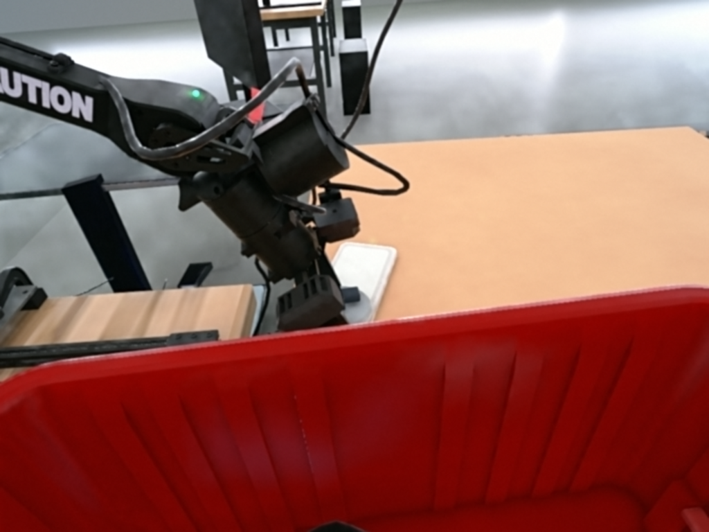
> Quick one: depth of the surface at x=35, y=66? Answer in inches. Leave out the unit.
12.8
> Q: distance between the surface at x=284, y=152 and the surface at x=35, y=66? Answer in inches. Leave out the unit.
7.4
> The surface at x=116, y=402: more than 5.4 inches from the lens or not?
yes
